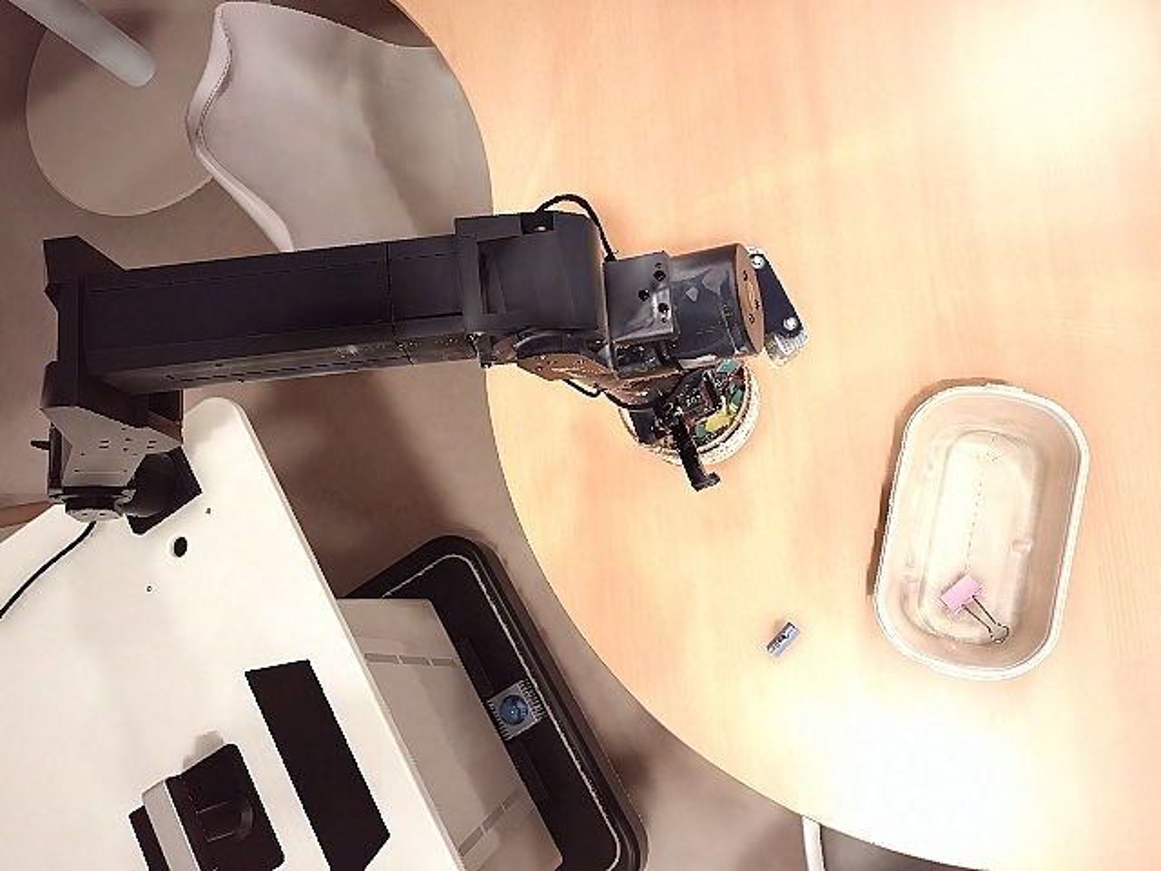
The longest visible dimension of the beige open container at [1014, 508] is 195 mm.
